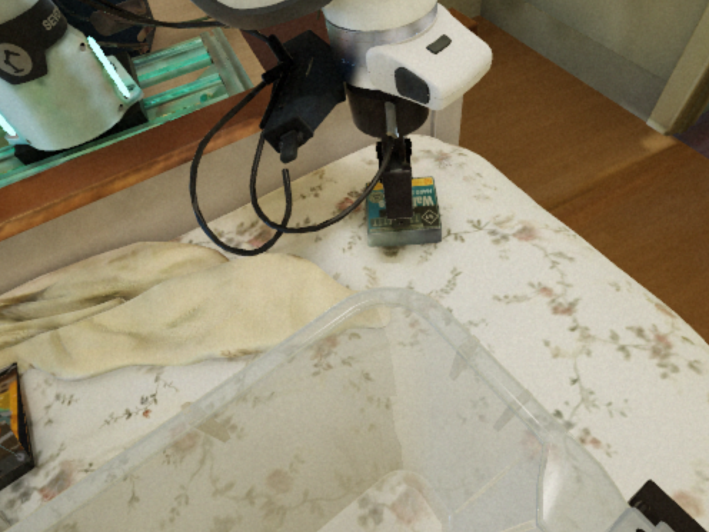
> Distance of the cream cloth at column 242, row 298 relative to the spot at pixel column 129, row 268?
0.163 metres
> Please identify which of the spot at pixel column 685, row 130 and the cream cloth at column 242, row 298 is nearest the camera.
the cream cloth at column 242, row 298
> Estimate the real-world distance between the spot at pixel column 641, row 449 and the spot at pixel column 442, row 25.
0.384 metres
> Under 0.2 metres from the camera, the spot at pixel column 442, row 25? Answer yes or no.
no
